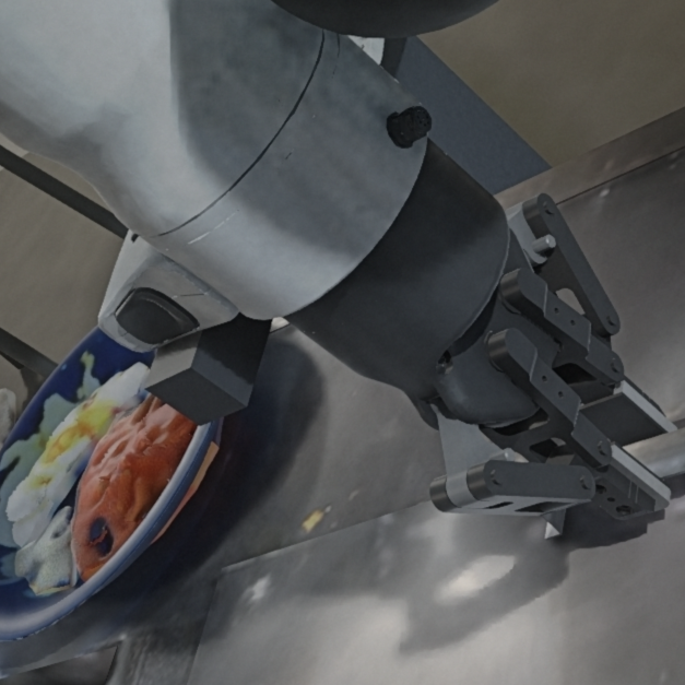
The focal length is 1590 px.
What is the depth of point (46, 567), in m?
0.91
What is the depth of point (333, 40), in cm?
46.7
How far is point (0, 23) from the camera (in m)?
0.41
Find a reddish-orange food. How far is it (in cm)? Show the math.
Location: (94, 516)
Edge pixels: (78, 546), (111, 487)
Apparent size = √((111 − 78)² + (546 − 487)²) = 68 px
True size ≈ 3.8 cm
Distance = focal length × true size / apparent size = 1590 × 3.8 / 68 = 88.9 cm
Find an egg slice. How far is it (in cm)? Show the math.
Location: (23, 500)
Edge pixels: (9, 519), (43, 478)
Apparent size = √((43 − 9)² + (519 − 478)²) = 53 px
True size ≈ 3.2 cm
Distance = focal length × true size / apparent size = 1590 × 3.2 / 53 = 96.0 cm
